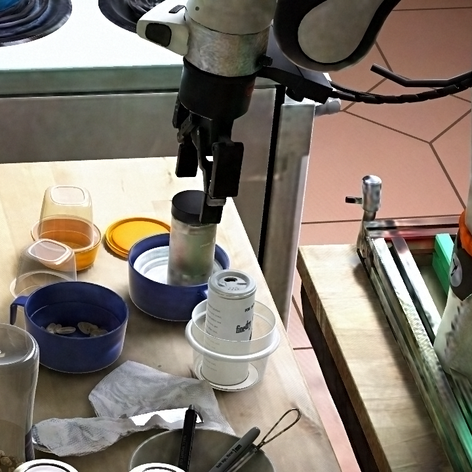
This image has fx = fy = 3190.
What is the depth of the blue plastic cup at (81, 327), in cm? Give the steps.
True size ≈ 10.3 cm
Opposite edges: (24, 327), (126, 327)
Size in pixels = 126 − 24 = 102 px
Distance = focal length × true size ÷ size in pixels = 3190 × 10.3 ÷ 102 = 322.1 cm
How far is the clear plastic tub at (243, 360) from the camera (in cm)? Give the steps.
True size ≈ 9.0 cm
Opposite edges: (189, 344), (278, 345)
Size in pixels = √((278 − 189)² + (345 − 344)²) = 89 px
Distance = focal length × true size ÷ size in pixels = 3190 × 9.0 ÷ 89 = 322.6 cm
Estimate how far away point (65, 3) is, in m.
3.913
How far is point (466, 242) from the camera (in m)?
3.240
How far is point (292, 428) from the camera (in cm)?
318.4
